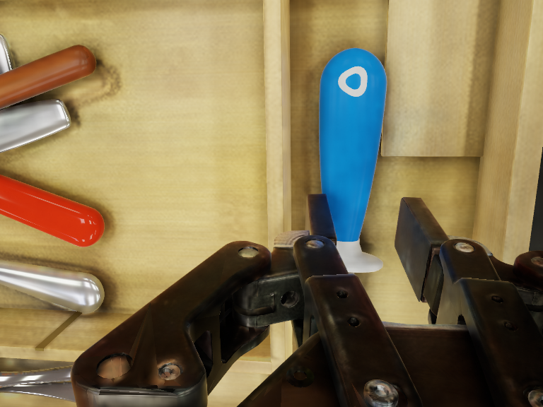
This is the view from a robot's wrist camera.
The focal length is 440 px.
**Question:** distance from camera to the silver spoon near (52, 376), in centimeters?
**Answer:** 20.6 centimeters.

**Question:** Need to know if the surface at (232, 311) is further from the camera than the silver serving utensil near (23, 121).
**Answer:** No.

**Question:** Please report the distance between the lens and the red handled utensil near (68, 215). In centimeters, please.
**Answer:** 19.0 centimeters.

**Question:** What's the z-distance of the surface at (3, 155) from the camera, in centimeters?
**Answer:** 19.8 centimeters.

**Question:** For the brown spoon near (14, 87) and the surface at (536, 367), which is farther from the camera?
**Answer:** The brown spoon near (14, 87).

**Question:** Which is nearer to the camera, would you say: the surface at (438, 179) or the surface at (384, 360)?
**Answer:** The surface at (384, 360).

